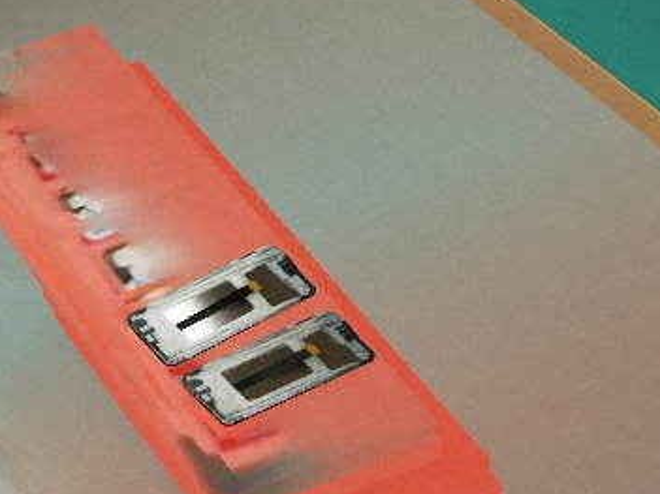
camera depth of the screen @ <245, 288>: 2.4 m.
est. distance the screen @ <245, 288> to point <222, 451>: 0.2 m.
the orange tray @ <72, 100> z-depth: 2.6 m.
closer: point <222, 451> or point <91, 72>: Point <222, 451>.
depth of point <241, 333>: 2.4 m.
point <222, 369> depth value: 2.3 m.
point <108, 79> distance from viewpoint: 2.7 m.
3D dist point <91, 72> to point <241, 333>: 0.4 m.
